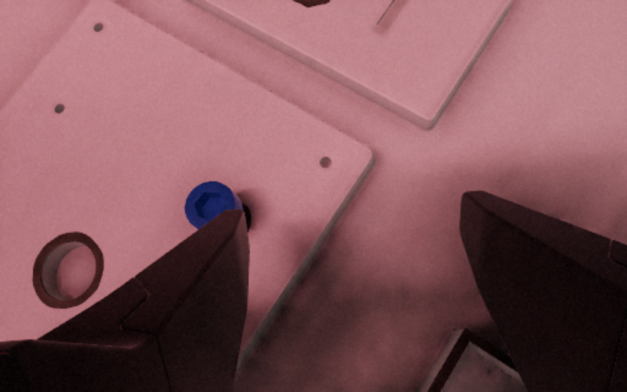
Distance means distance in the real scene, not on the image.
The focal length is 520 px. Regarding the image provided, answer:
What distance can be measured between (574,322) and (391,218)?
0.08 meters

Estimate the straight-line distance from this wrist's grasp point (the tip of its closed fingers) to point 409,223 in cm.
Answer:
4.1

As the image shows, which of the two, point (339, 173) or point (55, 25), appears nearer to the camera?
point (339, 173)

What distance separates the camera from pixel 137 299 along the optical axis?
0.07m

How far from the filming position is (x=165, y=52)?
0.540ft

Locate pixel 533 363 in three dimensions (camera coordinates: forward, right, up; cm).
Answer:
(8.6, 3.6, -2.8)

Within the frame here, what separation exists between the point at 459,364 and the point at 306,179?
0.207ft

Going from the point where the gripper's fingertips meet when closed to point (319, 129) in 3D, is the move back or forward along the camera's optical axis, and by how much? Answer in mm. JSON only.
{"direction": "forward", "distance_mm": 38}

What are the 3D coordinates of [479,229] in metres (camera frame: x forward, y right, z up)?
(0.100, 0.032, -0.006)

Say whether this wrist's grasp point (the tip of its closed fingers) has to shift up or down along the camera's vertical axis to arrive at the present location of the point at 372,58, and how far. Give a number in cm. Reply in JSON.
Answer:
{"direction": "up", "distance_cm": 4.7}

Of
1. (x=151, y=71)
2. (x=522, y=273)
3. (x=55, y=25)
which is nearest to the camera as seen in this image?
(x=522, y=273)

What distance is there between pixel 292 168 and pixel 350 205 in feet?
0.07

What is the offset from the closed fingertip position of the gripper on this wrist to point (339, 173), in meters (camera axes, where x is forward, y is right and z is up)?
(0.033, -0.001, 0.012)

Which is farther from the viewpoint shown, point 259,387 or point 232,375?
point 259,387

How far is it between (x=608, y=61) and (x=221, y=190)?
0.12 metres

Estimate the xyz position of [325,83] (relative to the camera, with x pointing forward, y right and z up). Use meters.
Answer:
(0.164, 0.004, 0.036)

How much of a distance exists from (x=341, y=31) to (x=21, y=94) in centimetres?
10.5

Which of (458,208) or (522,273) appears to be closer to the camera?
(522,273)

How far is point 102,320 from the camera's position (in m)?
0.07

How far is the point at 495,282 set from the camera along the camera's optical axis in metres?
0.10

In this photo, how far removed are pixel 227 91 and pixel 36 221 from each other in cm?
6.9

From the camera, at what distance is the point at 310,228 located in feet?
0.47

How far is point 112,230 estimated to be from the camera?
0.494 feet

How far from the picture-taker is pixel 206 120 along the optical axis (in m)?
0.16

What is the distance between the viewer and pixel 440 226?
148 mm

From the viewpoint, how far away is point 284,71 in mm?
167

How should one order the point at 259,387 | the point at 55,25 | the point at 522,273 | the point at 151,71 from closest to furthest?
the point at 522,273, the point at 259,387, the point at 151,71, the point at 55,25
